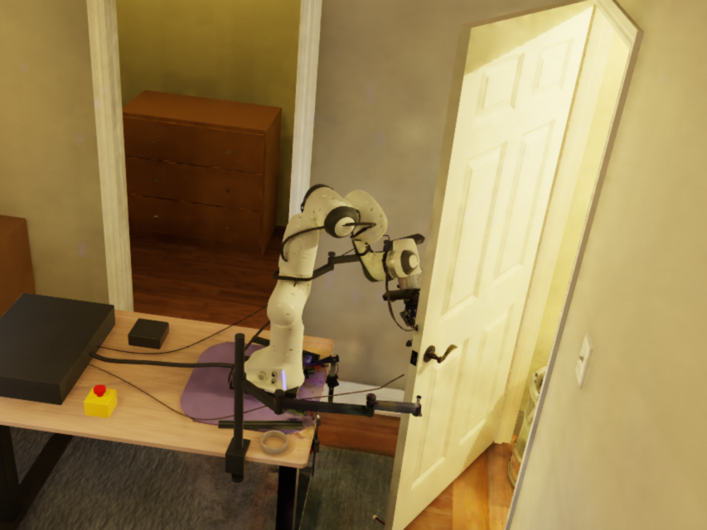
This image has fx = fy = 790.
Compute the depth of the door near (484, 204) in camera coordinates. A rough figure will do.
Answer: roughly 2.6 meters
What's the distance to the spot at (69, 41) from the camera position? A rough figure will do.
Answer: roughly 3.1 meters
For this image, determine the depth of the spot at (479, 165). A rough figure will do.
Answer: roughly 2.5 meters
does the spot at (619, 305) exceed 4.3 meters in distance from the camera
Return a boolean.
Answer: false
